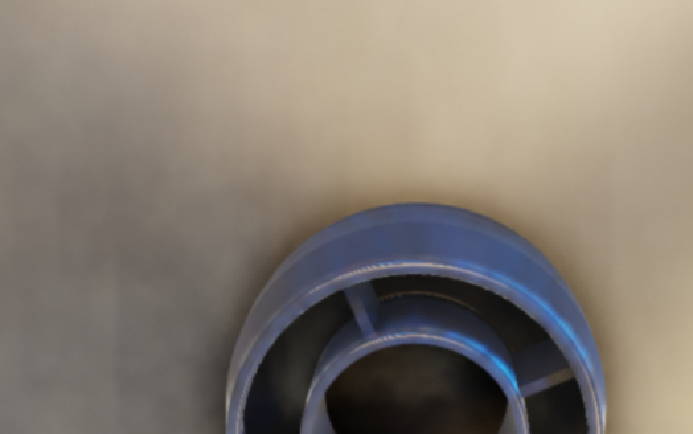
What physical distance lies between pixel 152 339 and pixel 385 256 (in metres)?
0.040

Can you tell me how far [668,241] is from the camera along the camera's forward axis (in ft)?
0.412

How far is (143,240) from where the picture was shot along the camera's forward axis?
13.1 cm

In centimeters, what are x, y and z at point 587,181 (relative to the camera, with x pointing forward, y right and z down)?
(12.5, 2.9, -0.4)

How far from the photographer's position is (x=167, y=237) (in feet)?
0.428

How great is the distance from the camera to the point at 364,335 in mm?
109

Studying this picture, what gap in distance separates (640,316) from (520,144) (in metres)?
0.026

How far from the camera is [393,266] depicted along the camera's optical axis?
10.5 cm

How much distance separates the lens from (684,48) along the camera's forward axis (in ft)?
0.399

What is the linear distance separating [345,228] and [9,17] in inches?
1.84

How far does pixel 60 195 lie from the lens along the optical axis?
5.14 inches

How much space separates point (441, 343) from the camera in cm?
10.7

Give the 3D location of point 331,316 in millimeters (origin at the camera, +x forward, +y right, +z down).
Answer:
(121, -2, 11)

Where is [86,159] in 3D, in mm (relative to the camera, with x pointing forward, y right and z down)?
(129, -31, -7)

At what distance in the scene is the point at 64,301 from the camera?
0.133 m
